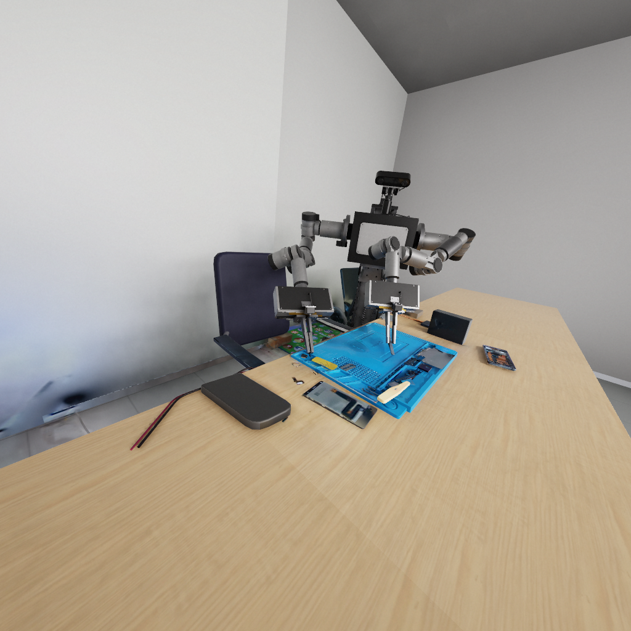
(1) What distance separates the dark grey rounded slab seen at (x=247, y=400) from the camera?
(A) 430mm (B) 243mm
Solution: A
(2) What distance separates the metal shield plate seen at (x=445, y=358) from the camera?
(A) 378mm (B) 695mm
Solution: B
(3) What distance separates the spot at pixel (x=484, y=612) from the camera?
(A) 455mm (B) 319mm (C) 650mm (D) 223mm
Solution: D
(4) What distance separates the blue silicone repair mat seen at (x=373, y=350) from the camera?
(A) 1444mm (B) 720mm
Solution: B
